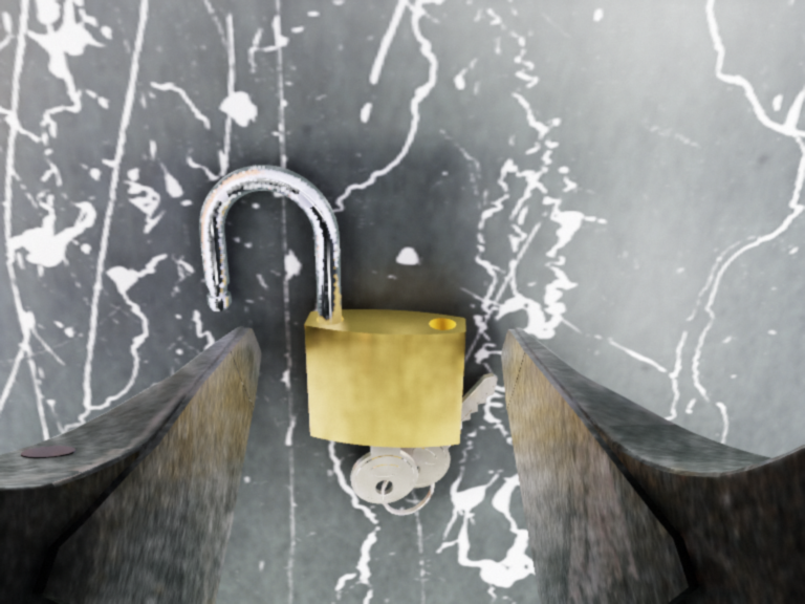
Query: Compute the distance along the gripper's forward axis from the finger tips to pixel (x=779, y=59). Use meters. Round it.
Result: 0.04 meters.
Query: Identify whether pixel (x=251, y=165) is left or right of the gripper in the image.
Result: Left.
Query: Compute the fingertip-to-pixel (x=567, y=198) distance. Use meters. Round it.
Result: 0.05 meters.
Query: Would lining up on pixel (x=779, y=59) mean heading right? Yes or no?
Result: Yes.
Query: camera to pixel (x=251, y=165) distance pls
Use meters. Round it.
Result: 0.15 meters.
